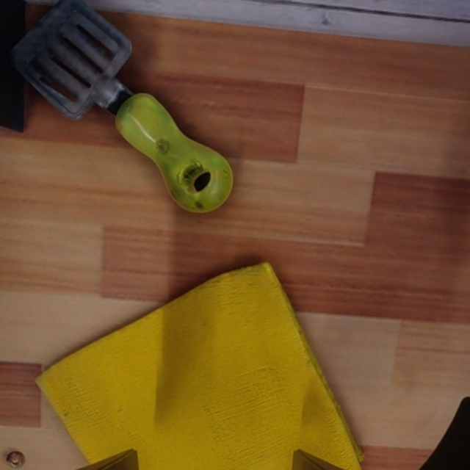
Query: Tell me which is closer to the gripper: point column 397, row 72 or point column 346, row 221.
Result: point column 346, row 221
Query: For the fingertips to meet point column 411, row 304, what sideways, vertical and forward/back shift is required in mm?
Result: 81 mm to the right, 46 mm up and 33 mm forward
